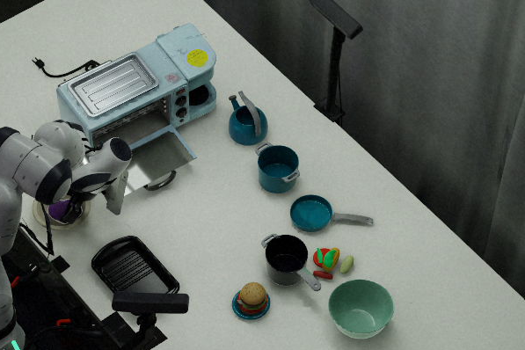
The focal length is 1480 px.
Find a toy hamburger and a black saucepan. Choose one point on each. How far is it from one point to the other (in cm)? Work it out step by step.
Toy hamburger: at (253, 300), depth ≈ 381.9 cm
Black saucepan: at (293, 267), depth ≈ 394.2 cm
Gap across the image ≈ 13.9 cm
Depth gap = 394.2 - 381.9 = 12.3 cm
Distance = sqrt(gap across the image^2 + depth gap^2) = sqrt(13.9^2 + 12.3^2) = 18.6 cm
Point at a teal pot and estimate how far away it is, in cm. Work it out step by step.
Pixel: (286, 172)
Opposite edges: (275, 145), (280, 193)
Apparent span = sqrt((280 - 275)^2 + (193 - 145)^2) = 48 px
Real span ≈ 13.5 cm
Depth = focal length * real span / apparent span = 1480 * 13.5 / 48 = 416.2 cm
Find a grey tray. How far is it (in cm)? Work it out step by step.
Pixel: (118, 89)
Opposite edges: (77, 101), (148, 66)
Apparent span = sqrt((148 - 77)^2 + (101 - 66)^2) = 79 px
Real span ≈ 22.6 cm
Depth = focal length * real span / apparent span = 1480 * 22.6 / 79 = 423.4 cm
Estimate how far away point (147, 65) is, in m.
4.086
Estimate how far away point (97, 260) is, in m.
3.959
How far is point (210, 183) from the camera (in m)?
4.112
